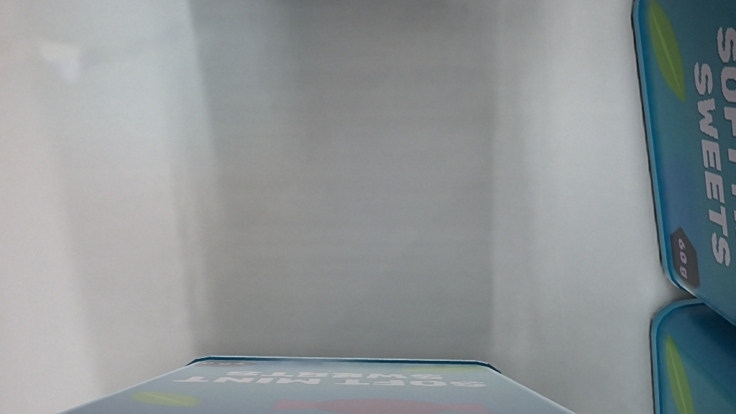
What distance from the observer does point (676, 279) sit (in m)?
0.190

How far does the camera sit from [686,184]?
17.0 centimetres

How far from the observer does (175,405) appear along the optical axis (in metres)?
0.102

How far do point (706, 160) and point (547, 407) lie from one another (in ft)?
0.262

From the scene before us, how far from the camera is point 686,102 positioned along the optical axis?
0.161 metres

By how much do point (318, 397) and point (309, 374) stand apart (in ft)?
0.120

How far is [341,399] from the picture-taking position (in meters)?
0.111

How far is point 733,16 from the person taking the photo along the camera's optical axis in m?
0.133

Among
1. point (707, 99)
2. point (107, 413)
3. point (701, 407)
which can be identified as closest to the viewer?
point (107, 413)

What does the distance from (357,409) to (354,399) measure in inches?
0.41

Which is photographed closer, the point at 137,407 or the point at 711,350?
the point at 137,407

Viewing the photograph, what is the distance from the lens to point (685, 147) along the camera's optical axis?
167 millimetres

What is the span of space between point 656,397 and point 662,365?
0.039 feet

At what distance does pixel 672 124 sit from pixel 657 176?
0.019 metres

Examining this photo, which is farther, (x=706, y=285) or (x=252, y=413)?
(x=706, y=285)

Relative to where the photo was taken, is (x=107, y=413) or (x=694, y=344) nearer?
(x=107, y=413)

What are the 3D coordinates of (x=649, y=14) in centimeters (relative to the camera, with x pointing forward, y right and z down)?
(17.3, 6.9, -4.7)

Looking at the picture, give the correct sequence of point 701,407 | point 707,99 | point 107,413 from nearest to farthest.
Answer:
point 107,413
point 707,99
point 701,407

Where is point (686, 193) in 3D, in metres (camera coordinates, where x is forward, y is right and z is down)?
(0.171, 0.077, -0.003)

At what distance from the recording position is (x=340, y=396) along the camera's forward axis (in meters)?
0.115

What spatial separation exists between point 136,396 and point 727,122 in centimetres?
12.3

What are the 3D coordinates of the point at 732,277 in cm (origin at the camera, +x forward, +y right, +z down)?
(15.5, 7.9, 1.5)

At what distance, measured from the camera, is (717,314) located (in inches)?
7.33
